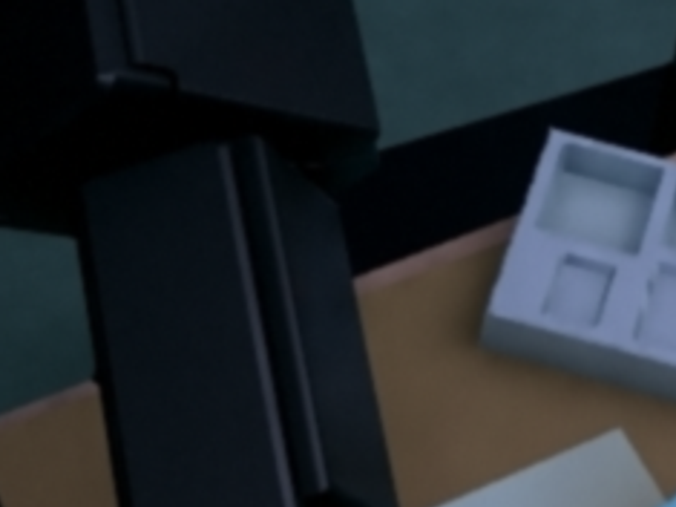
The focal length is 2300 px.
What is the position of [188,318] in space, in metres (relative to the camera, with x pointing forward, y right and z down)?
(0.596, -0.038, 0.016)

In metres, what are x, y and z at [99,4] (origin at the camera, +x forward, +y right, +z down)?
(0.595, -0.061, -0.064)

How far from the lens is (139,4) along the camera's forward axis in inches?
23.60

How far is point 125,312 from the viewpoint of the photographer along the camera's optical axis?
1.979 feet

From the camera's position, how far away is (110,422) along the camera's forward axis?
606mm

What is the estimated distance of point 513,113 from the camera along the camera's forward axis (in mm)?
1633

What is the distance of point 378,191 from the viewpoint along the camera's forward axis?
5.201ft

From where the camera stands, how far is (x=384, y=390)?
88.5 cm

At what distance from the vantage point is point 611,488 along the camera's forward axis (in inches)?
33.84

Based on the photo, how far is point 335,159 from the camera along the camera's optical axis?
0.652 metres

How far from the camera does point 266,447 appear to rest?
1.897ft

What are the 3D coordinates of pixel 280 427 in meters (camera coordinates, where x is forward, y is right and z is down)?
(0.581, -0.014, 0.043)
